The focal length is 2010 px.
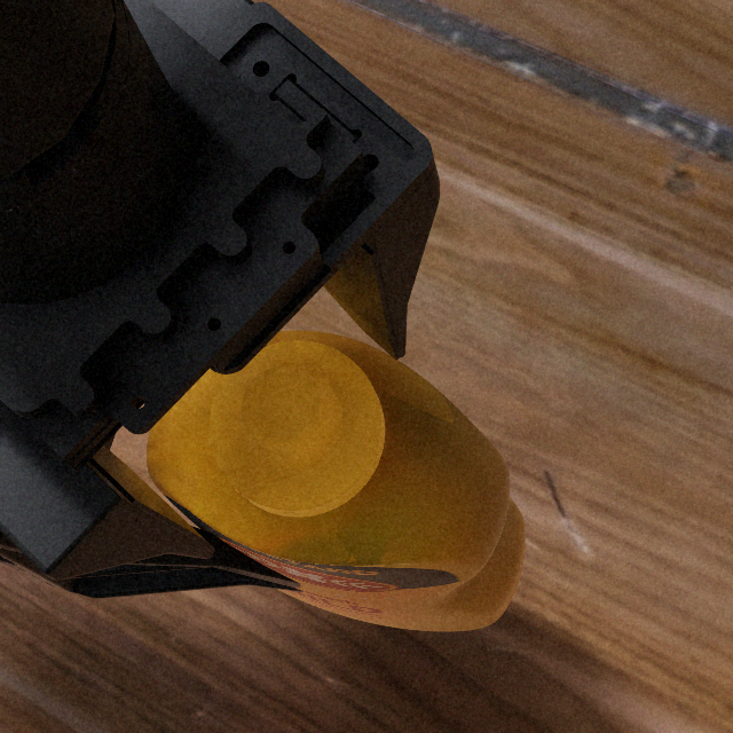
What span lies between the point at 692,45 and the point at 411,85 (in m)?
0.125

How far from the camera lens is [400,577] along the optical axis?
51.0 cm

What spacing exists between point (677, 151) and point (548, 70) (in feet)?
0.231

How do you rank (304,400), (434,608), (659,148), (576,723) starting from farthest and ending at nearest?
(659,148) > (576,723) > (434,608) > (304,400)

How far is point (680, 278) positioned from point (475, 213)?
0.086 metres

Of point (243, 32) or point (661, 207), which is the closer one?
point (243, 32)

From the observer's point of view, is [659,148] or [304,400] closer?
[304,400]

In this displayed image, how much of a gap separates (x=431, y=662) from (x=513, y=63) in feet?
0.987

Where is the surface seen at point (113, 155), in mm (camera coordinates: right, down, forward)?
(-42, -35, 337)

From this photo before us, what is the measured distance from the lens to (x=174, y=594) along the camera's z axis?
0.685 metres

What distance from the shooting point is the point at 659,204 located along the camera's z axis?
80.8 centimetres

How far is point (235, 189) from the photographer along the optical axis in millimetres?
373

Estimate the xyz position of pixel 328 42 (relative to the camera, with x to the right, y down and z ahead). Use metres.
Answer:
(-0.017, -0.139, 0.868)

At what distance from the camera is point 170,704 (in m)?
0.657

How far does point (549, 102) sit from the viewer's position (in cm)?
84.6

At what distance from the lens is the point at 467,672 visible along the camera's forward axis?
2.187ft

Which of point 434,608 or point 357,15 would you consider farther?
point 357,15

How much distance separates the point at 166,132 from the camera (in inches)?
14.17

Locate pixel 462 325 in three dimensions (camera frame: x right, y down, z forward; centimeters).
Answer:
(3.6, -1.5, 76.5)

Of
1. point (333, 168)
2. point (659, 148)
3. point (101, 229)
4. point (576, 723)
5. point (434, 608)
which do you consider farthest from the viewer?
point (659, 148)

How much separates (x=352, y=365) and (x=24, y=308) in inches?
4.47

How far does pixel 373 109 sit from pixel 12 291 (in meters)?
0.080

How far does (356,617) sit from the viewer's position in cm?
61.4
